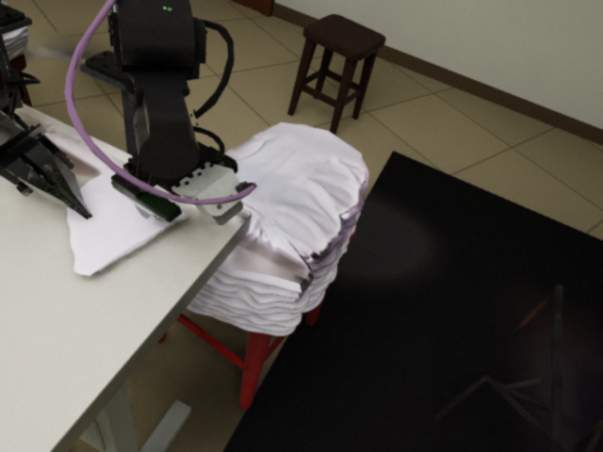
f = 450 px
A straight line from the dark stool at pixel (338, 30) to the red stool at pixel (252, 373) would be 160cm long.
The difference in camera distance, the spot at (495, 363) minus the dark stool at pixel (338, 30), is -55cm.
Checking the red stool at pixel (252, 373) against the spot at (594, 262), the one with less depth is the red stool at pixel (252, 373).
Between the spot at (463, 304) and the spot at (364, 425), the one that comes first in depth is the spot at (364, 425).
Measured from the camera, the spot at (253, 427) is 121cm away.
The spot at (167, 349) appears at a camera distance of 132cm.
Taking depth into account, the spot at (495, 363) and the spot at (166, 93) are 145cm apart.
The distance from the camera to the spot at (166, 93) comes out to 43cm.
